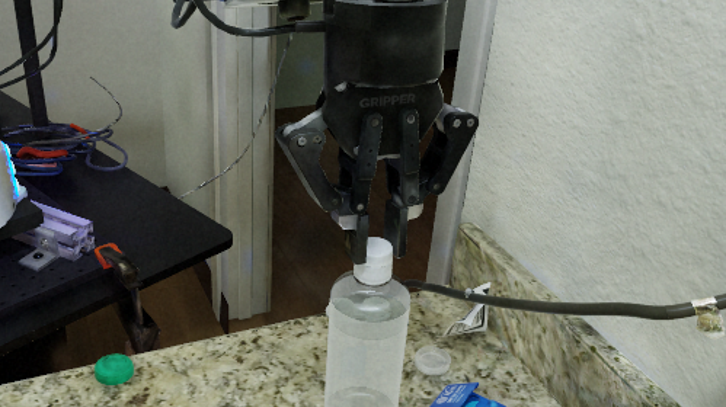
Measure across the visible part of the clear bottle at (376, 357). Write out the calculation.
Physical size ≈ 5.6 cm
Endpoints: (327, 354), (404, 360)
Size in the image = sqrt((404 - 327)^2 + (360 - 354)^2) = 77 px
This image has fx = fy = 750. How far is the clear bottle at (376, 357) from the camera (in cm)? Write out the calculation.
Distance from the camera = focal length * physical size / size in the image = 750 * 5.6 / 77 = 54.5 cm
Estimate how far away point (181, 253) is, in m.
1.020
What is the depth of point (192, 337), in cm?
196.1
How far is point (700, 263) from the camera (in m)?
0.512
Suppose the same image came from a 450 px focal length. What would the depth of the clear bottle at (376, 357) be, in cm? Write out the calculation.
Distance from the camera = focal length * physical size / size in the image = 450 * 5.6 / 77 = 32.7 cm
